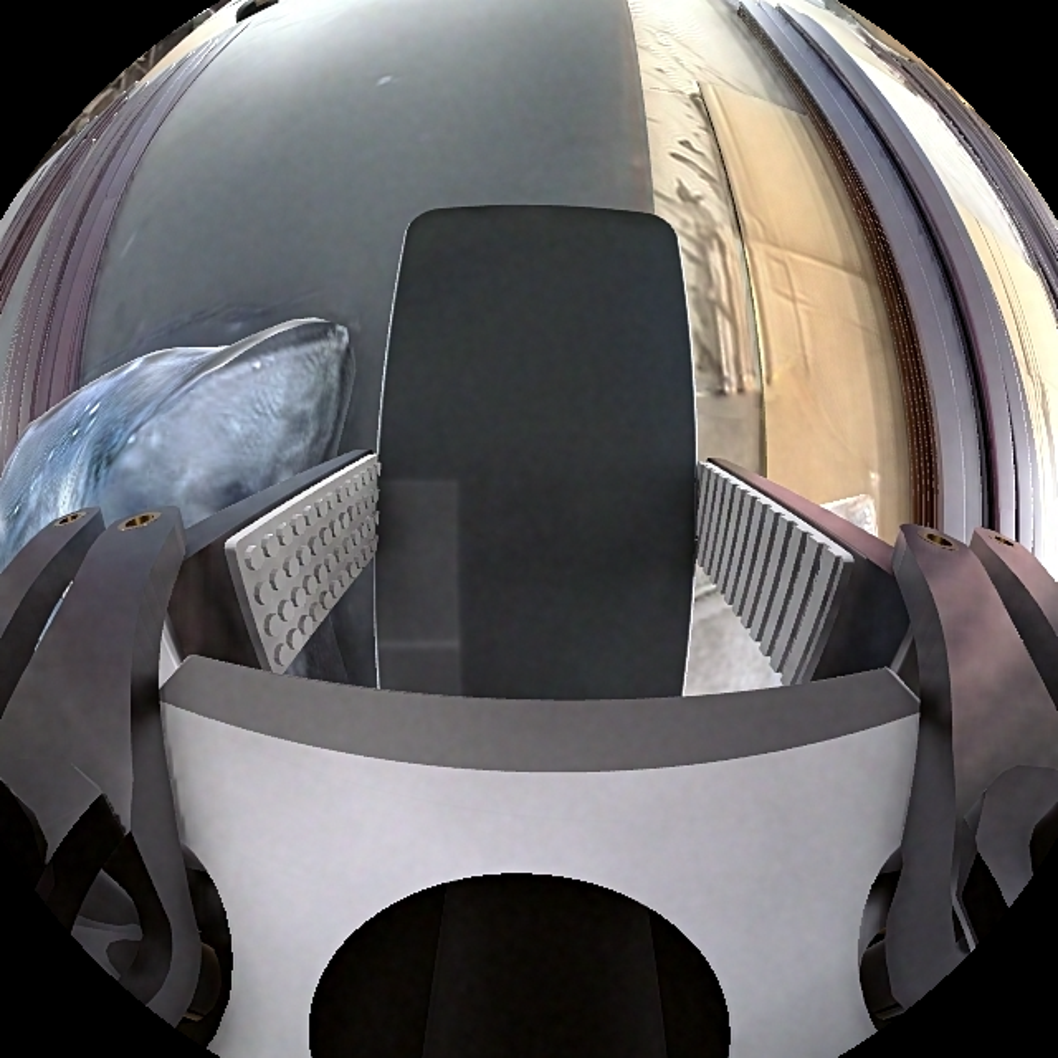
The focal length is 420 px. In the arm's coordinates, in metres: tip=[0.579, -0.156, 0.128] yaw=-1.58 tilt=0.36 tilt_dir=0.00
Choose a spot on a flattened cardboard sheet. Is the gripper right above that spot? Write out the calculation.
Flattened cardboard sheet: at (784, 237)
Going straight down, the gripper lands at: (538, 500)
Gap right in the image ≈ 0.166 m
Gap up in the image ≈ 0.193 m
Image right, in the arm's axes = (cos(yaw), sin(yaw)) = (cos(-1.58), sin(-1.58)) = (-0.009, -1.000)
Image up, in the arm's axes = (-sin(yaw), cos(yaw)) = (1.000, -0.009)
Move = gap right × image right + gap up × image up = 0.166 × (-0.009, -1.000) + 0.193 × (1.000, -0.009) = (0.192, -0.168) m
Target = tip + move = (0.579, -0.156) + (0.192, -0.168) = (0.771, -0.324) m
Length of the move = √(0.192² + (-0.168)²) = 0.255 m
Lined up (within 0.02 m)? 0.255 ≥ 0.02, so no
